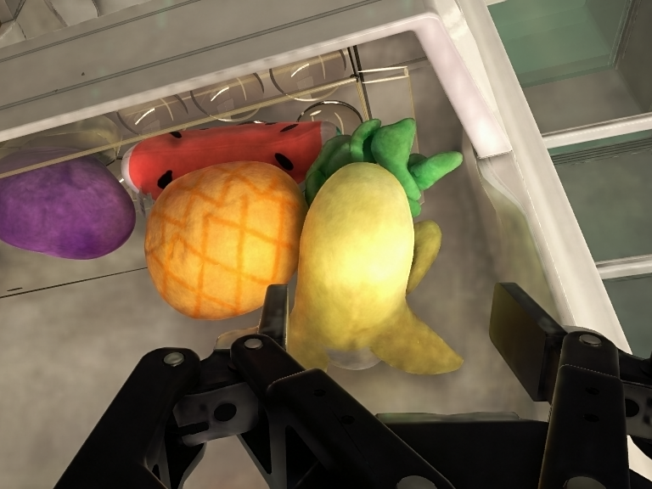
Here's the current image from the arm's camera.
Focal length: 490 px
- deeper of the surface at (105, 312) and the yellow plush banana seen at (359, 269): the surface at (105, 312)
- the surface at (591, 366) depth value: 11.2 centimetres
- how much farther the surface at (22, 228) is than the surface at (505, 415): 16.4 centimetres
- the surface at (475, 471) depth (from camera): 8.5 centimetres
